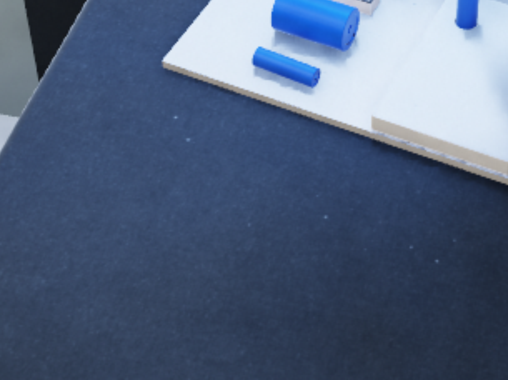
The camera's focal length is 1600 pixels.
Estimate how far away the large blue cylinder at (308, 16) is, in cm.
119.5
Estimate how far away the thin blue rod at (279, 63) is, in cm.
114.9
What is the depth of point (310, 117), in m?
1.141
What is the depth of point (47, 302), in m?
1.014
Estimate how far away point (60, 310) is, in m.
1.010
